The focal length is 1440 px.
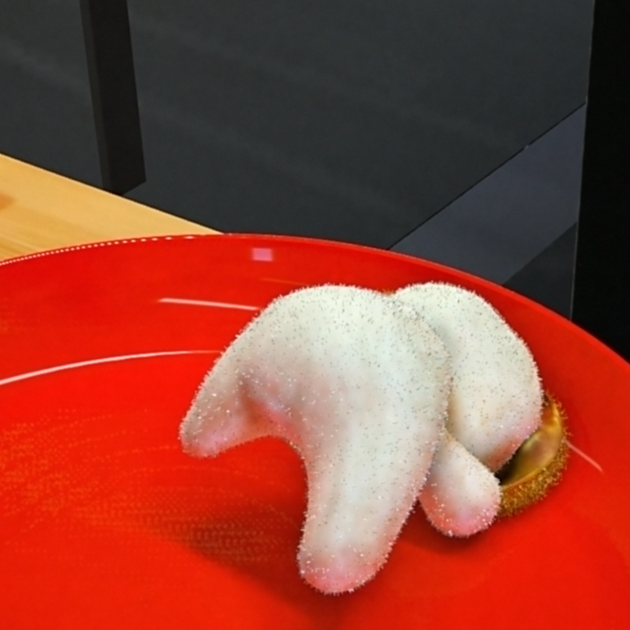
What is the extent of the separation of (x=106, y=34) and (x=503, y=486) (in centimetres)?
29.6

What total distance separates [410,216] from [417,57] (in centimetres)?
40.3

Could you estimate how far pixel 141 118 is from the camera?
5.581 feet

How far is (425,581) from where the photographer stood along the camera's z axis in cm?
23.5

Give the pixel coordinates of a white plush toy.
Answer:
[465,444]

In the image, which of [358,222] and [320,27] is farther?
[320,27]

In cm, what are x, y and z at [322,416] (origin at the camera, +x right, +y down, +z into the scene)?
(0.1, 1.5, 21.9)

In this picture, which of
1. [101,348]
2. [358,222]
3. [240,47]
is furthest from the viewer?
[240,47]

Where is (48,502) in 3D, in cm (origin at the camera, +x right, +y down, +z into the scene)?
(-4.7, 3.3, 25.7)

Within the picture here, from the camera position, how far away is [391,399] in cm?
21.9

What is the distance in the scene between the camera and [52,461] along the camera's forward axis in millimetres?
267

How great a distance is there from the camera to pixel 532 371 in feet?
0.83

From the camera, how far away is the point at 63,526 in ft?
0.82

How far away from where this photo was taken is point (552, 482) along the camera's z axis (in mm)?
255

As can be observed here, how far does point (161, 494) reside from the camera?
0.26m

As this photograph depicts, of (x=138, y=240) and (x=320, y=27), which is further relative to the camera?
(x=320, y=27)

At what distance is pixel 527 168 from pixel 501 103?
164 mm

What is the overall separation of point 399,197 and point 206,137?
0.27 metres
